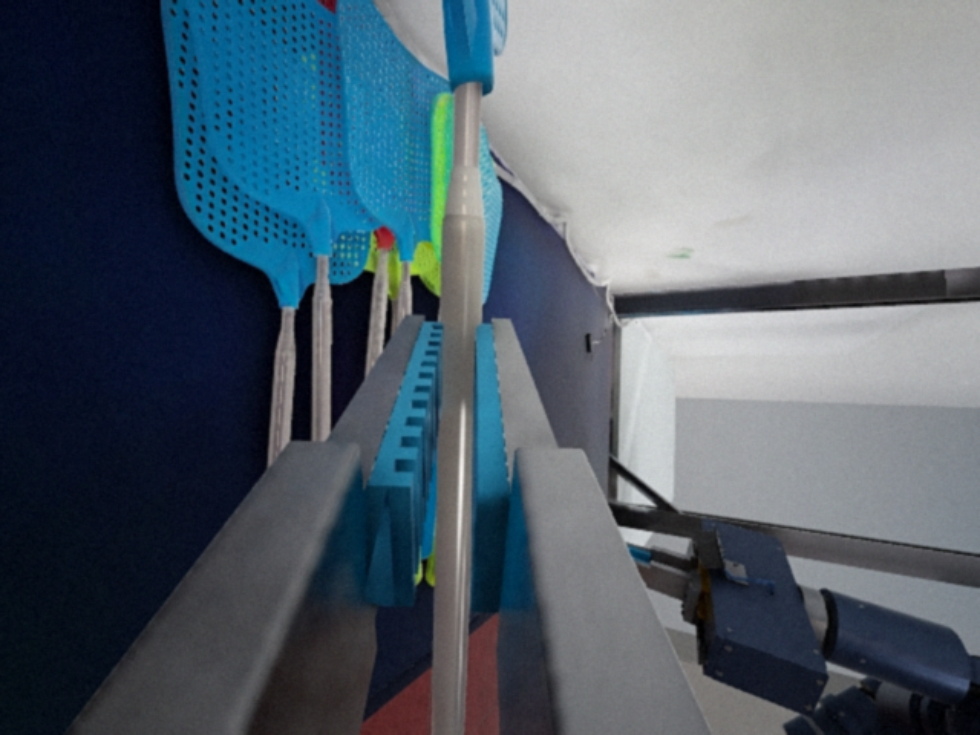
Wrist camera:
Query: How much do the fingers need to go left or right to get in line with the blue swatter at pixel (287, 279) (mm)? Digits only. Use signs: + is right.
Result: -77
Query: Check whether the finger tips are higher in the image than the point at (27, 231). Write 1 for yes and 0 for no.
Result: 0
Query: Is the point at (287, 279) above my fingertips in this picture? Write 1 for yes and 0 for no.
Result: 1
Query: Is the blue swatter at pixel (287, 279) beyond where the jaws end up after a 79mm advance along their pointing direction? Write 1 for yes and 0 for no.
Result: 1
